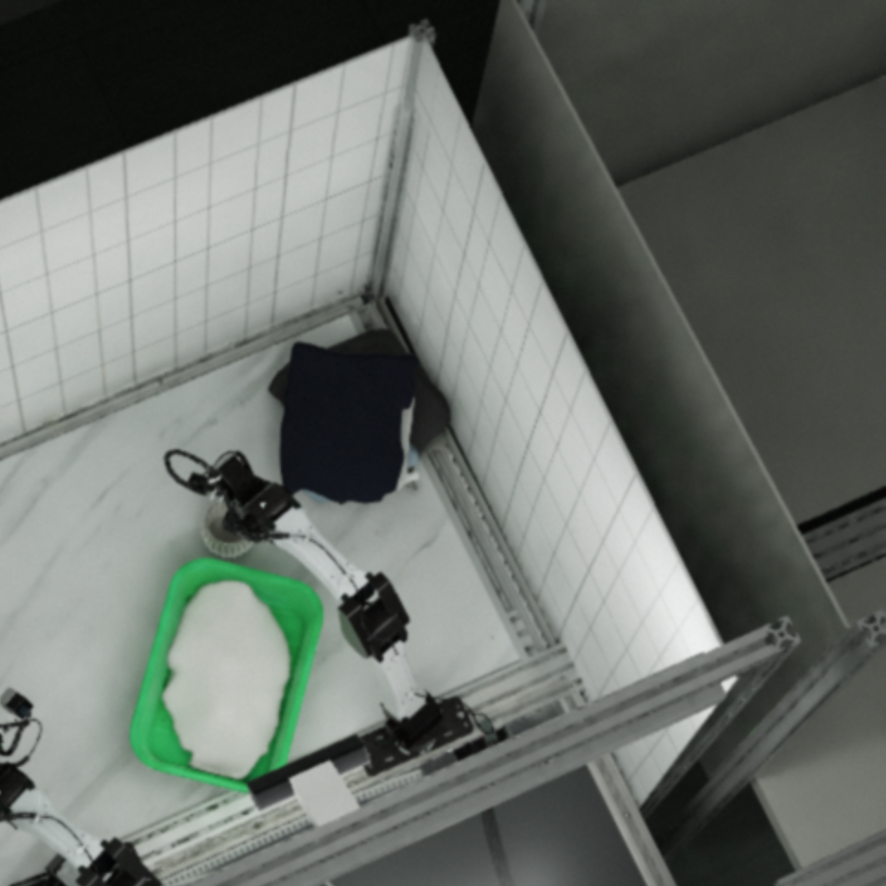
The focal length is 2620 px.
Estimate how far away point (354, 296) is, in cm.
467.7
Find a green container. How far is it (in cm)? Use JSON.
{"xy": [155, 729], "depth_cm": 442.3}
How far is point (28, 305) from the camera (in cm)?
406.9
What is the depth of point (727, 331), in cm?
466.3
